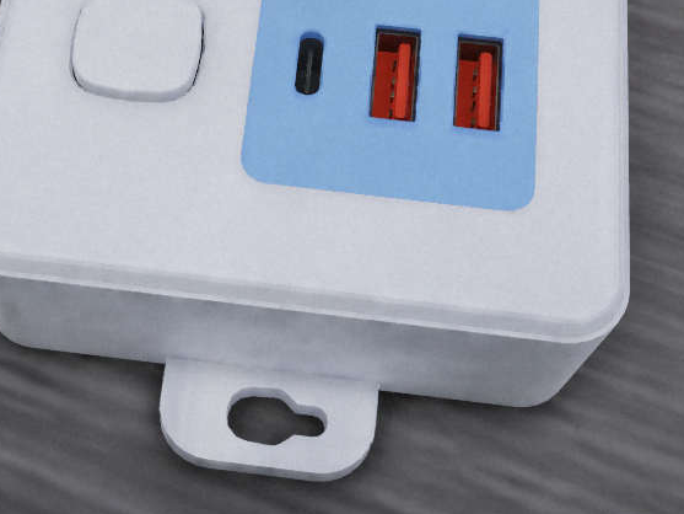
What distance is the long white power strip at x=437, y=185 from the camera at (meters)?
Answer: 0.161 m
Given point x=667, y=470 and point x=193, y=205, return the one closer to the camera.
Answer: Point x=193, y=205
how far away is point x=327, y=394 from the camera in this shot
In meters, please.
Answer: 0.176 m
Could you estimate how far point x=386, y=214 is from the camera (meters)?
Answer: 0.159 m
